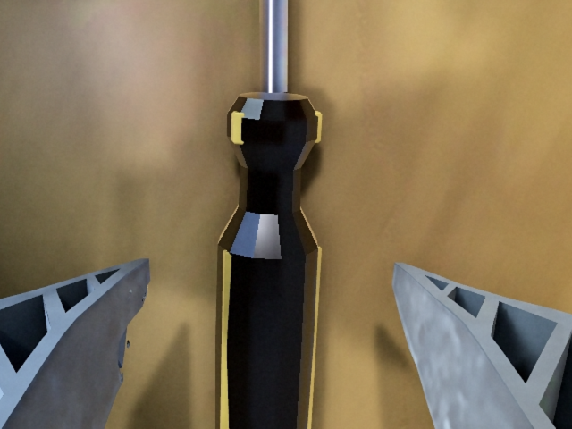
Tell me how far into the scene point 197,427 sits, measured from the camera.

That's 17.0 centimetres.

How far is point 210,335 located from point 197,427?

I get 2.6 centimetres.

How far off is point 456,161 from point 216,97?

It's about 5.4 centimetres.

